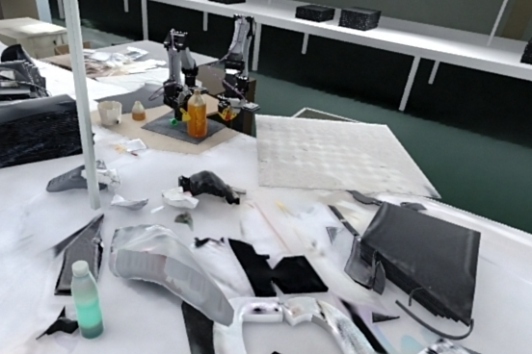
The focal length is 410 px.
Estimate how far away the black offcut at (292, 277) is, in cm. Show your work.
Physical size ≈ 25.7 cm
Opposite edges: (242, 266), (328, 286)
Size in the image = √((328 - 242)² + (286 - 266)²) = 88 px
Depth = focal length × physical size / size in the image = 410 × 25.7 / 88 = 119.7 cm
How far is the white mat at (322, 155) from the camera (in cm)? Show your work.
Physical size ≈ 75.1 cm
Opposite edges: (257, 150), (414, 162)
Size in the image = √((414 - 257)² + (162 - 150)²) = 157 px
Depth = focal length × physical size / size in the image = 410 × 75.1 / 157 = 196.1 cm
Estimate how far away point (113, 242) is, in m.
1.165
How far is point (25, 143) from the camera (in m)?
1.578
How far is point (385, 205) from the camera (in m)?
1.443
